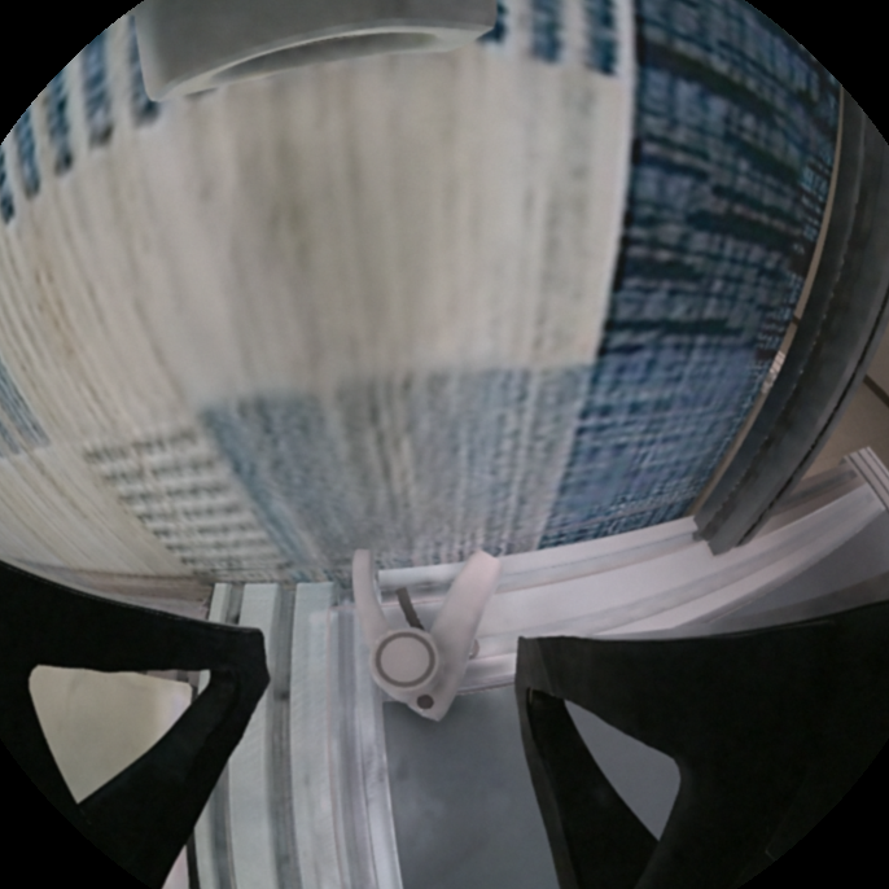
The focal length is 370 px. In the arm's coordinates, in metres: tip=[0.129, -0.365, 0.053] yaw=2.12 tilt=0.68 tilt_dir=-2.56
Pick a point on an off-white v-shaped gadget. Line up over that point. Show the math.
Off-white v-shaped gadget: pixel (394, 660)
Spot straight below the gripper: (412, 700)
Error right in the image ≈ -0.006 m
Error up in the image ≈ 0.014 m
Image right, in the arm's axes = (cos(yaw), sin(yaw)) = (cos(2.12), sin(2.12)) = (-0.522, 0.853)
Image up, in the arm's axes = (-sin(yaw), cos(yaw)) = (-0.853, -0.522)
Move = error right × image right + error up × image up = -0.006 × (-0.522, 0.853) + 0.014 × (-0.853, -0.522) = (-0.009, -0.012) m
Target = tip + move = (0.129, -0.365) + (-0.009, -0.012) = (0.120, -0.377) m
Distance to move = √((-0.009)² + (-0.012)²) = 0.015 m
Lined up to begin with (within 0.02 m)? 0.015 < 0.02, so yes
